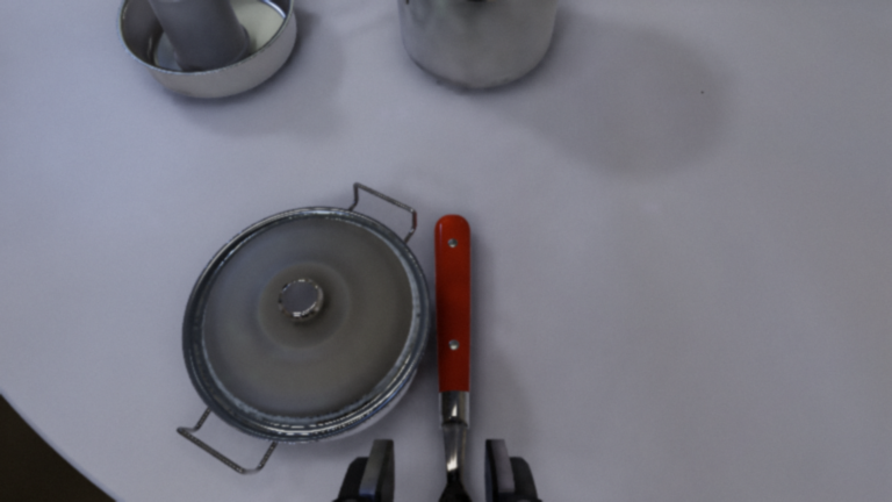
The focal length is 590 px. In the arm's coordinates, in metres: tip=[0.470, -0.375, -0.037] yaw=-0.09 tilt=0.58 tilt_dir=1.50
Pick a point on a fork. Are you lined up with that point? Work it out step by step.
Fork: at (453, 389)
Spot straight below the gripper: (442, 474)
Offset right in the image ≈ 0.004 m
Offset up in the image ≈ 0.032 m
Image right, in the arm's axes = (cos(yaw), sin(yaw)) = (cos(-0.09), sin(-0.09)) = (0.996, -0.090)
Image up, in the arm's axes = (-sin(yaw), cos(yaw)) = (0.090, 0.996)
Move = offset right * image right + offset up * image up = 0.004 * (0.996, -0.090) + 0.032 * (0.090, 0.996) = (0.007, 0.032) m
Target = tip + move = (0.470, -0.375) + (0.007, 0.032) = (0.477, -0.343) m
Distance to move = sqrt(0.007^2 + 0.032^2) = 0.033 m
Lined up (within 0.02 m)? 0.033 >= 0.02, so no
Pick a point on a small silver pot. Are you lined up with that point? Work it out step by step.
Small silver pot: at (336, 434)
Spot straight below the gripper: (442, 474)
Offset right in the image ≈ -0.039 m
Offset up in the image ≈ 0.011 m
Image right, in the arm's axes = (cos(yaw), sin(yaw)) = (cos(-0.09), sin(-0.09)) = (0.996, -0.090)
Image up, in the arm's axes = (-sin(yaw), cos(yaw)) = (0.090, 0.996)
Move = offset right * image right + offset up * image up = -0.039 * (0.996, -0.090) + 0.011 * (0.090, 0.996) = (-0.038, 0.014) m
Target = tip + move = (0.470, -0.375) + (-0.038, 0.014) = (0.432, -0.361) m
Distance to move = sqrt((-0.038)^2 + 0.014^2) = 0.040 m
Lined up (within 0.02 m)? 0.040 >= 0.02, so no
